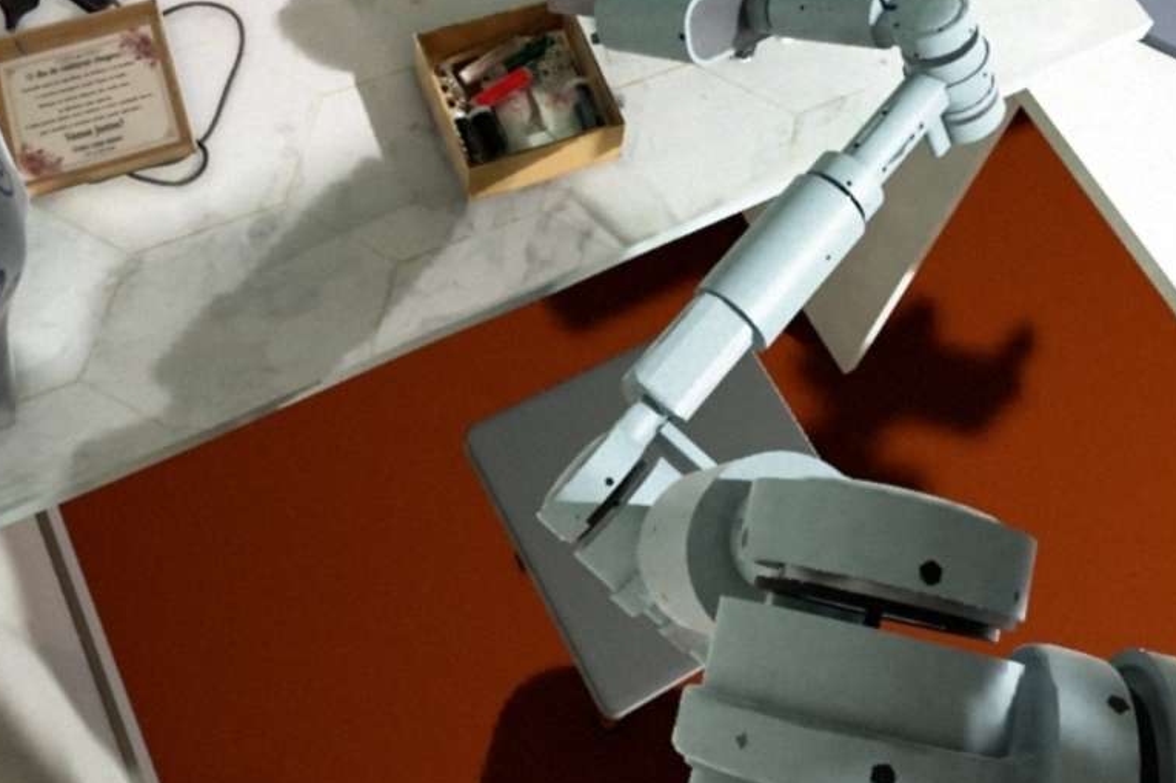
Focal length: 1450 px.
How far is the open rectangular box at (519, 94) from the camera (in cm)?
111.7
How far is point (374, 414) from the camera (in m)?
1.849
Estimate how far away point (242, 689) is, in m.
1.672
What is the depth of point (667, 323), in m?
1.975
